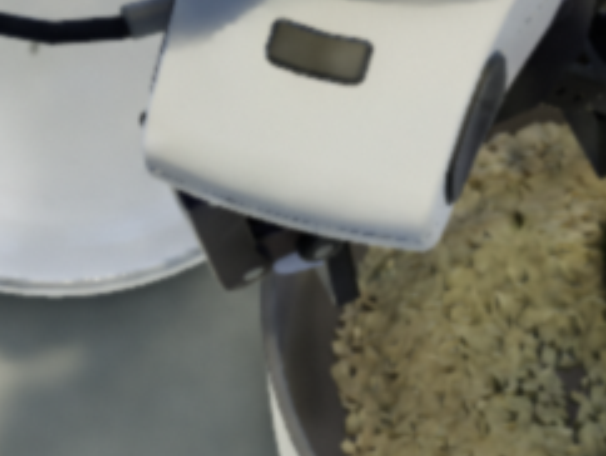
Query: From the spot at [321, 141], how far is the spot at [56, 181]?
[1] 0.40 m
[2] 0.23 m
Result: [1] 0.40 m
Query: Camera distance of the spot at [281, 241]?
[1] 0.65 m
[2] 0.38 m
[3] 1.87 m
[4] 1.10 m
Result: [4] 1.10 m
Query: the spot at [93, 26] vs the spot at [151, 51], which is further away
[1] the spot at [93, 26]
[2] the spot at [151, 51]
Result: [2] the spot at [151, 51]
